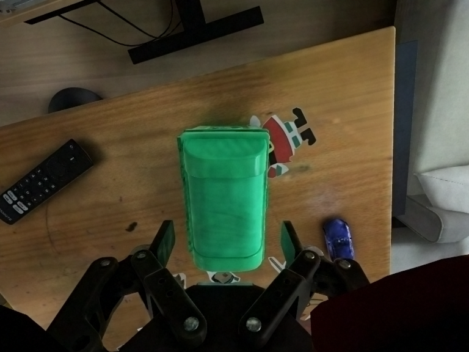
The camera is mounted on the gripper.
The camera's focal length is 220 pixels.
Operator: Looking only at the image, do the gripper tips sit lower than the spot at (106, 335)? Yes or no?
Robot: no
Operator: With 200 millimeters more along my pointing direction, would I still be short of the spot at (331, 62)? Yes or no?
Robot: no
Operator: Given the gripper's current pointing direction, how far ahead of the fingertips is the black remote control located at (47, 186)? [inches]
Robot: 3.3 inches
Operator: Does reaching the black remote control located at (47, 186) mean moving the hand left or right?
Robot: left
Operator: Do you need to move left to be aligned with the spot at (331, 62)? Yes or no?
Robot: no
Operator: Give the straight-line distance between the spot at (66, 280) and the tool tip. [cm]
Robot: 32.5 centimeters
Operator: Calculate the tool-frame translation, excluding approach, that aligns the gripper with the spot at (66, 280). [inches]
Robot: 10.1 inches to the left / 6.8 inches down
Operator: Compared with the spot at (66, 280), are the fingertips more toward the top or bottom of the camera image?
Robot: top
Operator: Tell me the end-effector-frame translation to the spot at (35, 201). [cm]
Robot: 24.3 centimeters to the left / 2.7 centimeters down / 8.3 centimeters forward
